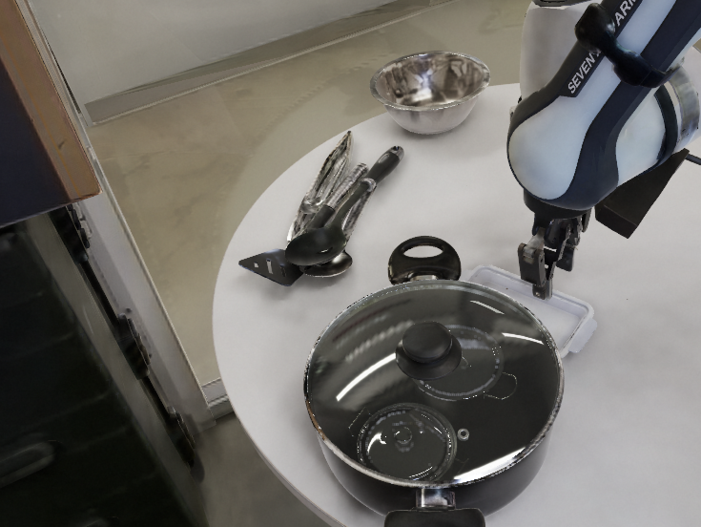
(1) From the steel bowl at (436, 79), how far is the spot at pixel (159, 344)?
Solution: Around 777 millimetres.
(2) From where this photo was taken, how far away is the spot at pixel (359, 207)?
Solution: Around 1045 millimetres.
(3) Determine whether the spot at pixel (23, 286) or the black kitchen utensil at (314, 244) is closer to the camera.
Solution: The spot at pixel (23, 286).
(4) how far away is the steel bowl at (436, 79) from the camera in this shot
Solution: Around 1235 millimetres.
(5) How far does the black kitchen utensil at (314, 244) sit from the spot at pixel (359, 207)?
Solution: Around 108 millimetres.
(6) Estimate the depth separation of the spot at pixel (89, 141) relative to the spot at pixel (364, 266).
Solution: Around 215 millimetres.
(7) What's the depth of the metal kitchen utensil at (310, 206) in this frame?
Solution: Around 1047 millimetres.
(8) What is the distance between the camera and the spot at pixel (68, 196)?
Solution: Around 799 millimetres.
